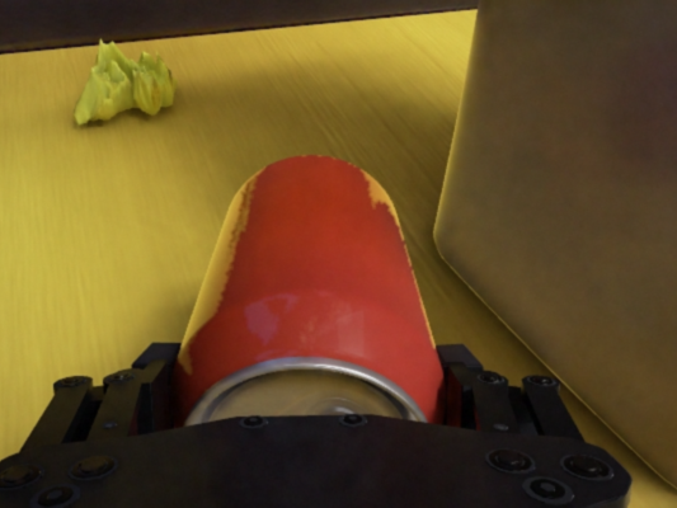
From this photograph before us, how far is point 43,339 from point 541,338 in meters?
0.227

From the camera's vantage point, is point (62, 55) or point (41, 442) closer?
point (41, 442)

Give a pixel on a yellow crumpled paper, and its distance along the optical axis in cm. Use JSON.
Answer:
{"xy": [131, 80], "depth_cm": 38.3}

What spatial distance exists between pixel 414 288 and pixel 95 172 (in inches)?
10.33

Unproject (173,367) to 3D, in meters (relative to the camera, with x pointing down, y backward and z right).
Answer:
(0.027, -0.134, -0.039)

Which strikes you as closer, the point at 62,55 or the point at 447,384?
the point at 447,384

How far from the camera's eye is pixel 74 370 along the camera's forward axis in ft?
0.804

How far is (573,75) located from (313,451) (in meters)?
0.168

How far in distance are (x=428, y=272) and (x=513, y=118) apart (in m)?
0.103

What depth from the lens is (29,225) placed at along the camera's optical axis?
305 mm

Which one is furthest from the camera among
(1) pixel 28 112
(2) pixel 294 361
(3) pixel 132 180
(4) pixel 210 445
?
(1) pixel 28 112

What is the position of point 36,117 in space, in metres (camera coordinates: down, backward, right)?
(-0.093, -0.379, -0.205)

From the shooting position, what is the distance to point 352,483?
7.7 centimetres

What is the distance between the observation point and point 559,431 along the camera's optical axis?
3.96 inches

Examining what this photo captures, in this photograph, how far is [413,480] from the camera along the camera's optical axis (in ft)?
0.255

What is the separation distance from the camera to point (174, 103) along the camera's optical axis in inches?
16.00

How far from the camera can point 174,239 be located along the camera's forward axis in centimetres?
30.8

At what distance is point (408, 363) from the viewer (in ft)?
0.393
